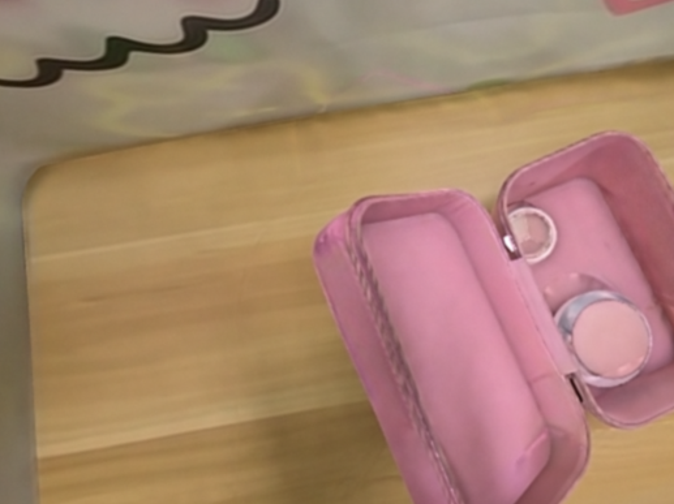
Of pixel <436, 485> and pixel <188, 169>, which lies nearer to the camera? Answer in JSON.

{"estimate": "pixel <436, 485>"}

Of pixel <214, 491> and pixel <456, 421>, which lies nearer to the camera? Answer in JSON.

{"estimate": "pixel <456, 421>"}

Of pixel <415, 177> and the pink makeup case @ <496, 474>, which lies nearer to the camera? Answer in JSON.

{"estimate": "pink makeup case @ <496, 474>"}

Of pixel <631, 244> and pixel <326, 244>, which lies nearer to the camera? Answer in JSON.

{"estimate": "pixel <326, 244>"}

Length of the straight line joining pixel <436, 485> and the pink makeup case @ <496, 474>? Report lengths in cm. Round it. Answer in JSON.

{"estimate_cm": 6}

